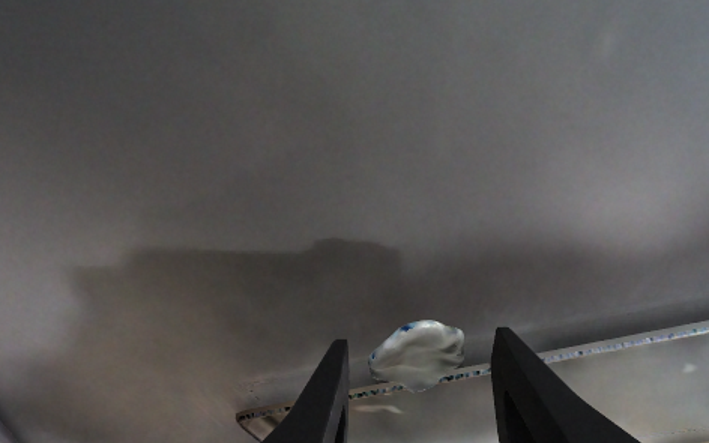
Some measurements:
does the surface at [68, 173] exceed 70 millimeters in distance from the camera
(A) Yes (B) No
(A) Yes
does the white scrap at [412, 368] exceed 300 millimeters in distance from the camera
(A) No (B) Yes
(A) No
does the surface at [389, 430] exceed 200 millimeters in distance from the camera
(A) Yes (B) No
(A) Yes
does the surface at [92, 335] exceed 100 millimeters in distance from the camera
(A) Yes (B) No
(A) Yes
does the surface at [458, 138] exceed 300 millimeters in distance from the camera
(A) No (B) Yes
(A) No
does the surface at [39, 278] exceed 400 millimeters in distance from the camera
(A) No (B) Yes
(A) No
